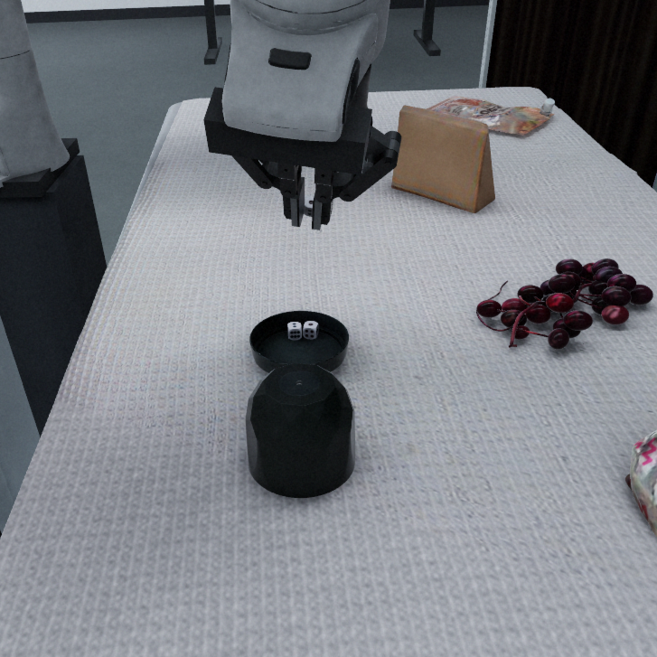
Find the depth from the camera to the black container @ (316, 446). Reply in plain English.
The black container @ (316, 446) has a depth from the camera of 42.9 cm.
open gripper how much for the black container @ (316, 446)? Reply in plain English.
Measured across, the black container @ (316, 446) comes to 7.1 cm.
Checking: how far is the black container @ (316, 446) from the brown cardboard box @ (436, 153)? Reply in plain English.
The straight-line distance between the black container @ (316, 446) and the brown cardboard box @ (436, 153) is 50.3 cm.
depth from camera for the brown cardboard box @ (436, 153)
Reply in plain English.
Looking through the camera, the brown cardboard box @ (436, 153) is about 79.9 cm away.
